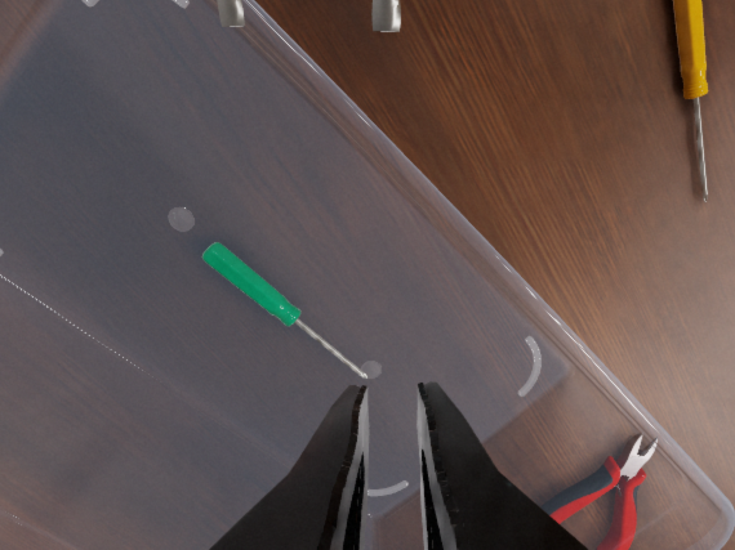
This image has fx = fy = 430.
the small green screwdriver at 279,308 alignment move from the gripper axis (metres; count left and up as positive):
(0.05, -0.04)
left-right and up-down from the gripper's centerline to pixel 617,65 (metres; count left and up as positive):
(-0.10, 0.06)
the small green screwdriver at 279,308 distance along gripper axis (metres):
0.10
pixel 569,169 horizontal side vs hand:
right
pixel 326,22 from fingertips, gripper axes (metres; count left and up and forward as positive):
(0.03, 0.08, 0.13)
